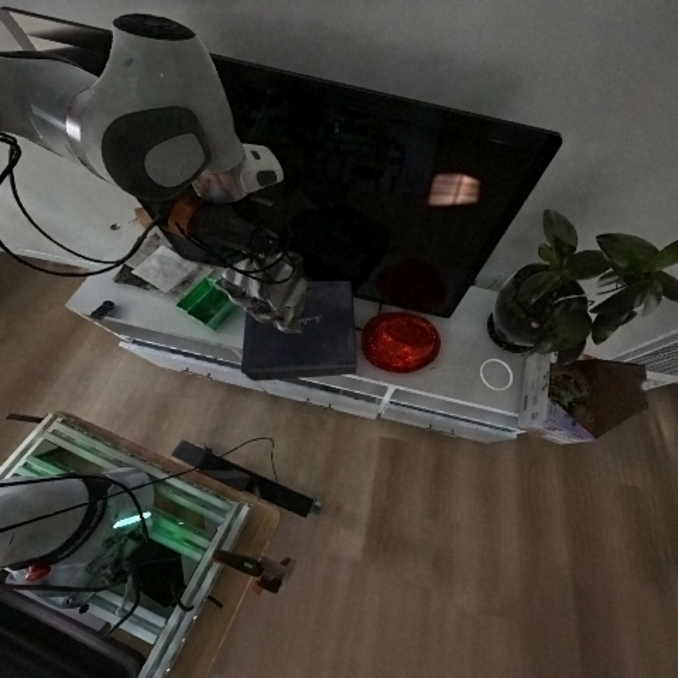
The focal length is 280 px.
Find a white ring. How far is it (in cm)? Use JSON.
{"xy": [492, 376], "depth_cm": 92.6}
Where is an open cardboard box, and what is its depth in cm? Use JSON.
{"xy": [610, 387], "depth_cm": 74.8}
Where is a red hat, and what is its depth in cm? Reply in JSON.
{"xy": [380, 343], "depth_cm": 86.7}
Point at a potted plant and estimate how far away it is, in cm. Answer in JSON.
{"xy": [533, 312], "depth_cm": 79.2}
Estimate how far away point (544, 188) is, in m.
0.769
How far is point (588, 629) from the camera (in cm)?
115.6
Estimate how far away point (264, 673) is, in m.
1.020
